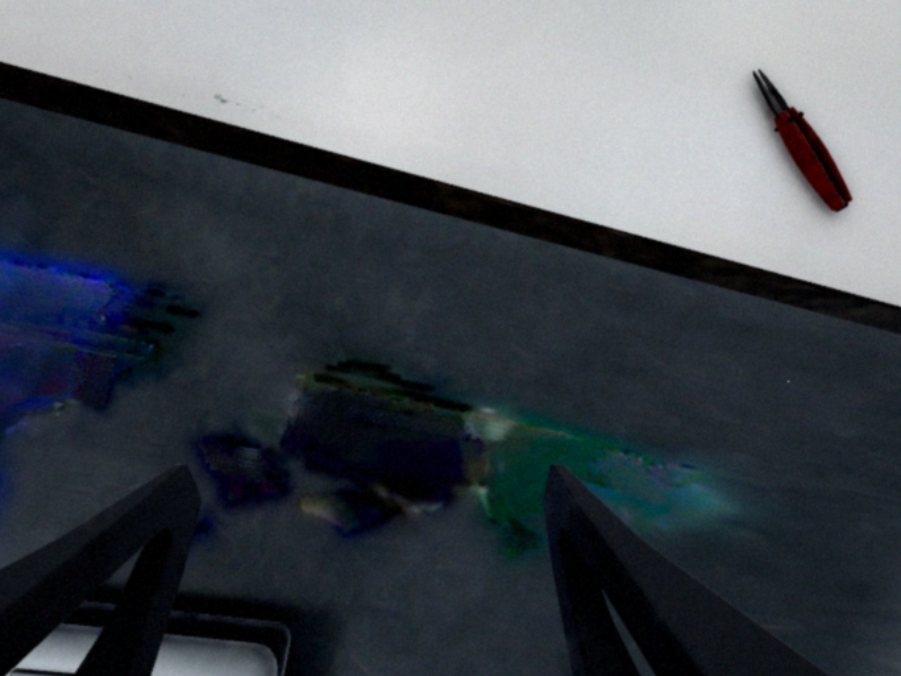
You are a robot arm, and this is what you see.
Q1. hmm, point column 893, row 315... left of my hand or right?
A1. Right

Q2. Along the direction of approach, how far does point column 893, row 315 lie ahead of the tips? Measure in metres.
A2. 0.167 meters

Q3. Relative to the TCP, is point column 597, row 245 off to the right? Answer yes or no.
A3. Yes

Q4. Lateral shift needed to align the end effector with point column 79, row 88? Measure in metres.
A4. Left 0.143 meters

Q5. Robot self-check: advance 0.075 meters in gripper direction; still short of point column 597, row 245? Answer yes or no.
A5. Yes

